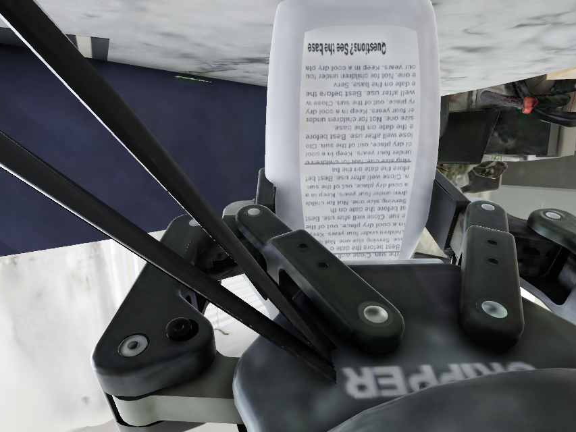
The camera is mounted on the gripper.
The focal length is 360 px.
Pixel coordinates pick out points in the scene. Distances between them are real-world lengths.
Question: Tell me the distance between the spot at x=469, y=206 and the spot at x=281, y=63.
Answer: About 3.3 inches apart.

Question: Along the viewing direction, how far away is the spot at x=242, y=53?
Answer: The spot at x=242, y=53 sits about 9.3 inches away.

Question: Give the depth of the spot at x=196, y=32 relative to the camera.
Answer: Roughly 7.6 inches.

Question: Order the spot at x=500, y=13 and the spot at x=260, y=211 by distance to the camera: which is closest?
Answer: The spot at x=260, y=211 is closer.

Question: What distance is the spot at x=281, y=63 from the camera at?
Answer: I'd estimate 5.2 inches.

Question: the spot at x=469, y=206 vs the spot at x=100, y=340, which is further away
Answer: The spot at x=469, y=206 is the farther one.

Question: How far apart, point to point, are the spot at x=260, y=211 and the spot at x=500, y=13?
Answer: Just about 6.2 inches.

